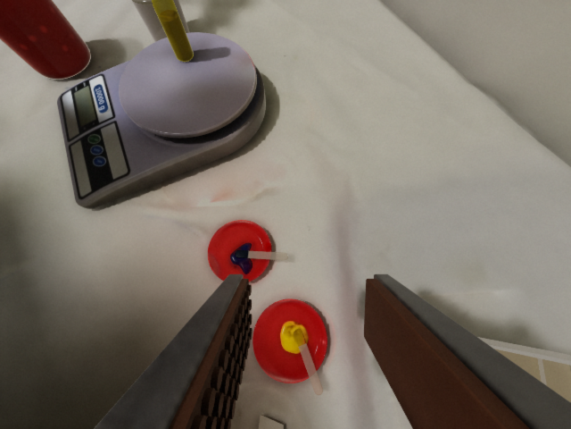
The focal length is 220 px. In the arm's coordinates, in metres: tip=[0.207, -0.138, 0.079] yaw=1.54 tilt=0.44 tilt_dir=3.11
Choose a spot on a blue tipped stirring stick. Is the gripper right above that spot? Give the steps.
Blue tipped stirring stick: pixel (266, 255)
Where the gripper would land: (293, 295)
Error right in the image ≈ -0.025 m
Error up in the image ≈ 0.035 m
Image right, in the arm's axes = (cos(yaw), sin(yaw)) = (cos(1.54), sin(1.54)) = (0.031, 1.000)
Image up, in the arm's axes = (-sin(yaw), cos(yaw)) = (-1.000, 0.031)
Move = error right * image right + error up * image up = -0.025 * (0.031, 1.000) + 0.035 * (-1.000, 0.031) = (-0.036, -0.024) m
New position = tip + move = (0.207, -0.138) + (-0.036, -0.024) = (0.171, -0.162) m
Length of the move = sqrt((-0.036)^2 + (-0.024)^2) = 0.043 m
Lined up (within 0.02 m)? 0.043 >= 0.02, so no
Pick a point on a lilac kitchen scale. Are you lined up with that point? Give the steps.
Lilac kitchen scale: pixel (211, 103)
Where the gripper would land: (293, 295)
Error right in the image ≈ -0.082 m
Error up in the image ≈ 0.182 m
Image right, in the arm's axes = (cos(yaw), sin(yaw)) = (cos(1.54), sin(1.54)) = (0.031, 1.000)
Image up, in the arm's axes = (-sin(yaw), cos(yaw)) = (-1.000, 0.031)
Move = error right * image right + error up * image up = -0.082 * (0.031, 1.000) + 0.182 * (-1.000, 0.031) = (-0.185, -0.076) m
New position = tip + move = (0.207, -0.138) + (-0.185, -0.076) = (0.022, -0.214) m
Length of the move = sqrt((-0.185)^2 + (-0.076)^2) = 0.200 m
Lined up (within 0.02 m)? 0.200 >= 0.02, so no
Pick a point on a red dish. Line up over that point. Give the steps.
Red dish: pixel (284, 319)
Where the gripper would land: (293, 295)
Error right in the image ≈ -0.008 m
Error up in the image ≈ -0.019 m
Image right, in the arm's axes = (cos(yaw), sin(yaw)) = (cos(1.54), sin(1.54)) = (0.031, 1.000)
Image up, in the arm's axes = (-sin(yaw), cos(yaw)) = (-1.000, 0.031)
Move = error right * image right + error up * image up = -0.008 * (0.031, 1.000) + (-0.019) * (-1.000, 0.031) = (0.019, -0.009) m
New position = tip + move = (0.207, -0.138) + (0.019, -0.009) = (0.226, -0.147) m
Length of the move = sqrt(0.019^2 + (-0.009)^2) = 0.021 m
Lined up to begin with (within 0.02 m)? 0.021 >= 0.02, so no
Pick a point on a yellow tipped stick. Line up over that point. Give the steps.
Yellow tipped stick: pixel (307, 359)
Where the gripper would land: (293, 295)
Error right in the image ≈ 0.010 m
Error up in the image ≈ -0.048 m
Image right, in the arm's axes = (cos(yaw), sin(yaw)) = (cos(1.54), sin(1.54)) = (0.031, 1.000)
Image up, in the arm's axes = (-sin(yaw), cos(yaw)) = (-1.000, 0.031)
Move = error right * image right + error up * image up = 0.010 * (0.031, 1.000) + (-0.048) * (-1.000, 0.031) = (0.048, 0.009) m
New position = tip + move = (0.207, -0.138) + (0.048, 0.009) = (0.255, -0.129) m
Length of the move = sqrt(0.048^2 + 0.009^2) = 0.049 m
Lined up to begin with (within 0.02 m)? 0.049 >= 0.02, so no
